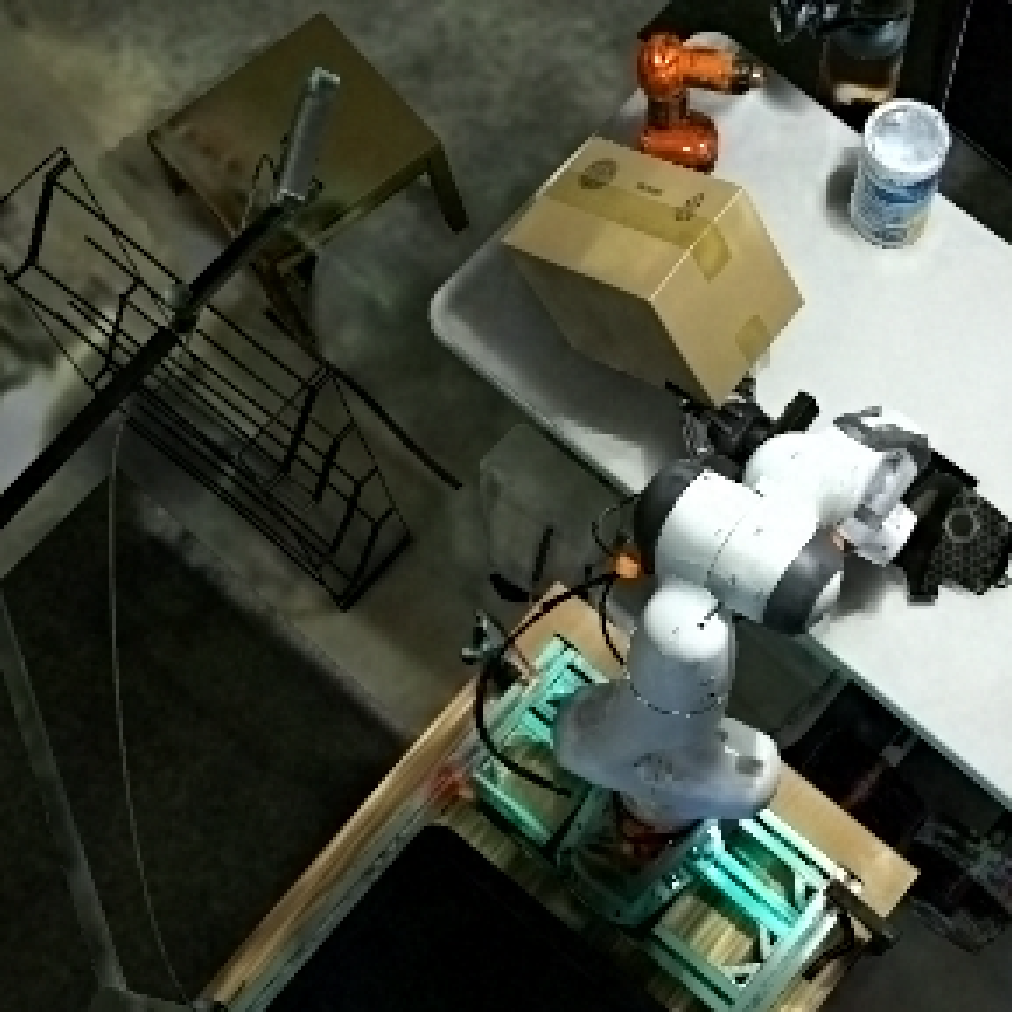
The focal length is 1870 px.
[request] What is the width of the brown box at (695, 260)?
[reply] Approximately 0.34 m
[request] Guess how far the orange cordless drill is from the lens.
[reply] Approximately 2.36 m
